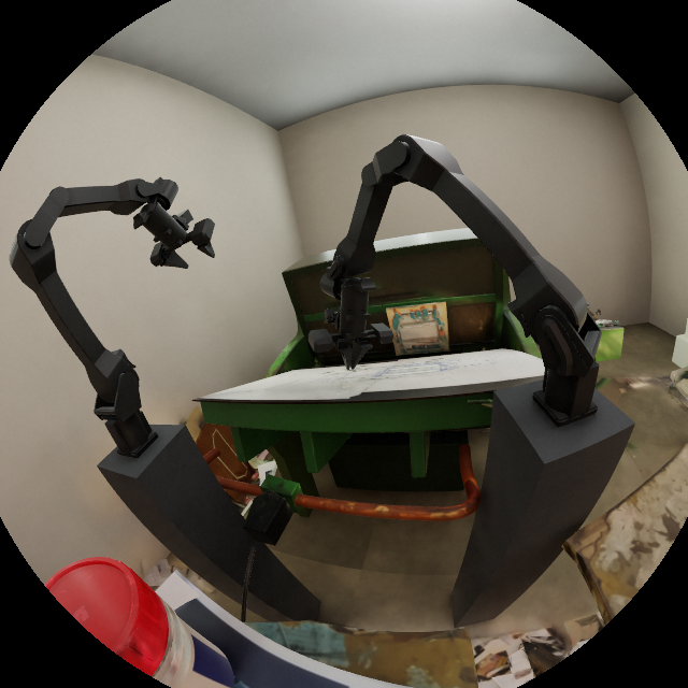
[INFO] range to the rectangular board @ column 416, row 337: 1111 millimeters
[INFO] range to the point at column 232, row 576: 352 millimeters
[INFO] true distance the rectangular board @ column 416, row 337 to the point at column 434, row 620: 1143 millimeters
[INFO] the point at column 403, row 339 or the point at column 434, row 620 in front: the point at column 434, row 620
